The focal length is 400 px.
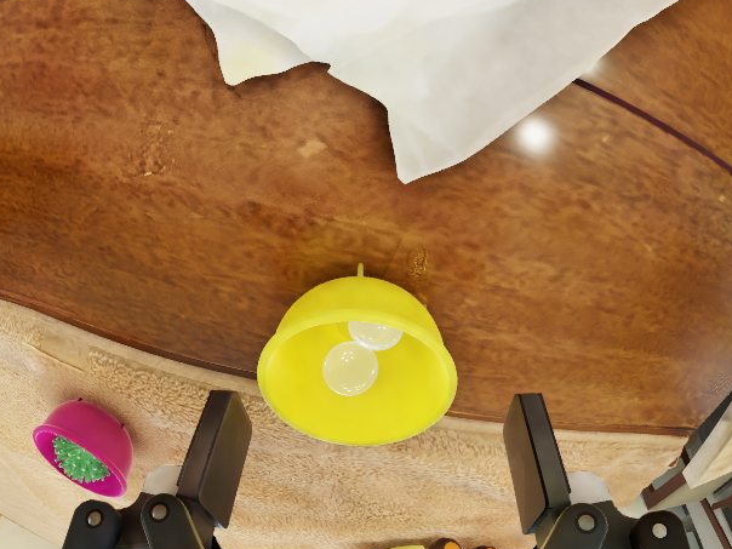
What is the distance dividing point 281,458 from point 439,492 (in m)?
0.091

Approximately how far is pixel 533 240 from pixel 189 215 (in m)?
0.115

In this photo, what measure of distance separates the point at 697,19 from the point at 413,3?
9.9cm

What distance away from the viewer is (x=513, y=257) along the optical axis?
129 millimetres

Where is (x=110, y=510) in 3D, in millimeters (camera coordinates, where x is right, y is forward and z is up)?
(-63, 73, -57)

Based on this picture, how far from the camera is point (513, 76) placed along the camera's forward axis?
0.286 ft

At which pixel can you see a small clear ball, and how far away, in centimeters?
(343,362), 14.1 centimeters

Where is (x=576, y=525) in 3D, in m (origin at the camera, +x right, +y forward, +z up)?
(0.044, 0.066, -0.055)

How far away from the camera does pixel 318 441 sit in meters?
0.173

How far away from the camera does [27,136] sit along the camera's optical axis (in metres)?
0.108

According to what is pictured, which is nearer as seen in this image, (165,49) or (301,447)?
(165,49)

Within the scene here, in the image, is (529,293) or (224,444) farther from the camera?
(529,293)

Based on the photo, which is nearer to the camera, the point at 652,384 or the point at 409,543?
the point at 652,384

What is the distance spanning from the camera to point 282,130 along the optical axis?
10.9cm

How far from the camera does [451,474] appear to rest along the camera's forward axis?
0.180 metres

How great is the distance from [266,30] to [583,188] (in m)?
0.105

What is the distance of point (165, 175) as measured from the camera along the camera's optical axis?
0.117m

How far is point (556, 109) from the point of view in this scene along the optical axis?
101 millimetres
